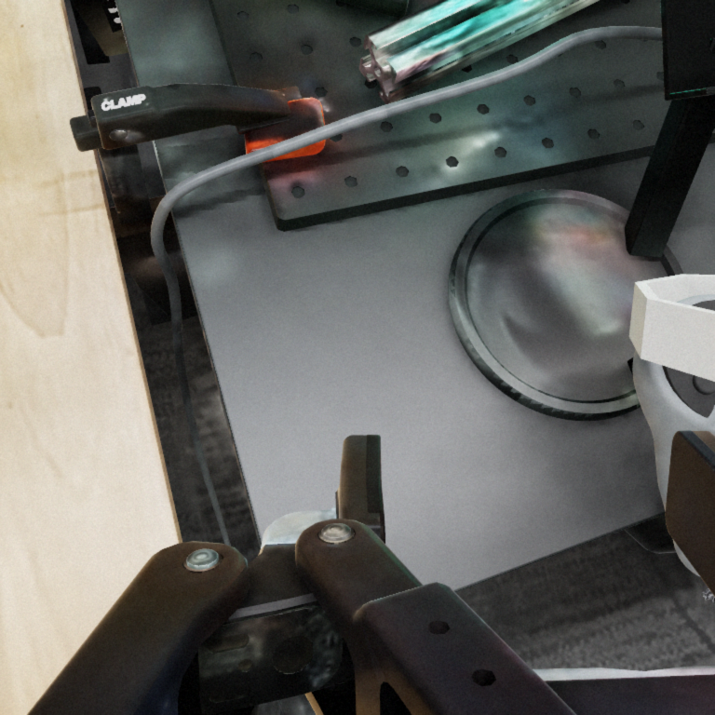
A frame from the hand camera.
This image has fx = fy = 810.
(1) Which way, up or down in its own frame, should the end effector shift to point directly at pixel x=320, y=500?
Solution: down
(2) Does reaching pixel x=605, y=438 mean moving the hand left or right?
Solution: right
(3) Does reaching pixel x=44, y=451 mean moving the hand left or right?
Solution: left
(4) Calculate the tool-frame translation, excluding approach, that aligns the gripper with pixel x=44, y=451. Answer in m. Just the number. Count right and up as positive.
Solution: -0.168, -0.070
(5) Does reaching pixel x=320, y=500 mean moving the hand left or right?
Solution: left
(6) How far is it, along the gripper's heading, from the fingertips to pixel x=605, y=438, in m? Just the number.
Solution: 0.183
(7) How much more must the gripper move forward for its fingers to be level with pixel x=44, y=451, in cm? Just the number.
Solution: 15.5
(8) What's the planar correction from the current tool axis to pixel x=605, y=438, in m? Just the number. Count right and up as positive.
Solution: 0.073, -0.074
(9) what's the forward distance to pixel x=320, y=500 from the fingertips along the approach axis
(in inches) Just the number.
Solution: 5.9
